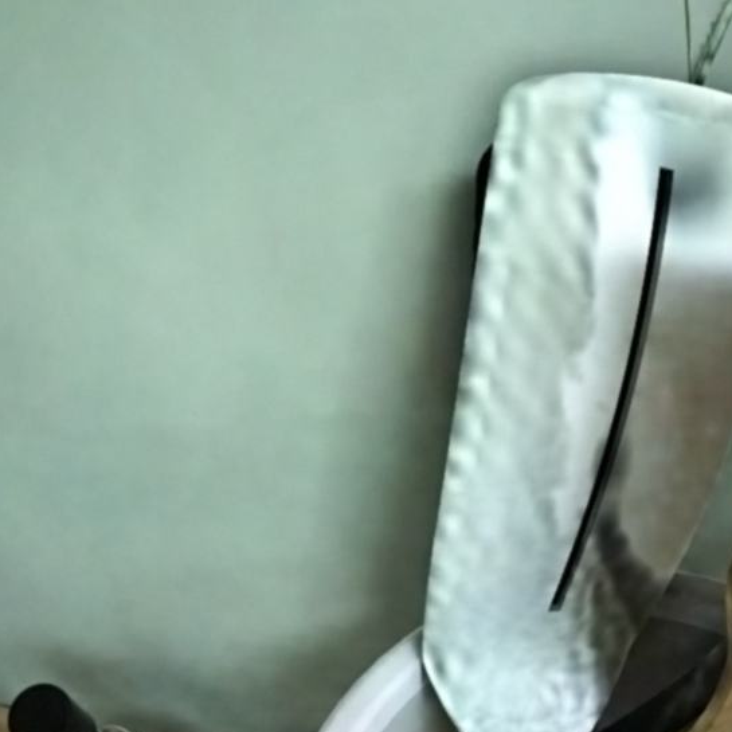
Distance of the spot at pixel <451, 96> from the lens?
Answer:
9.6 centimetres
Estimate the distance that separates the silver spatula located at <602, 194> and the spot at pixel <637, 50>.
Answer:
4.3 centimetres
In terms of distance from the camera, does the silver spatula located at <602, 194> exceed the spot at pixel <160, 285>?
Answer:
no
How much deeper does the spot at pixel <646, 662> sit in the image than the spot at pixel <216, 223>?
Answer:
2.2 centimetres
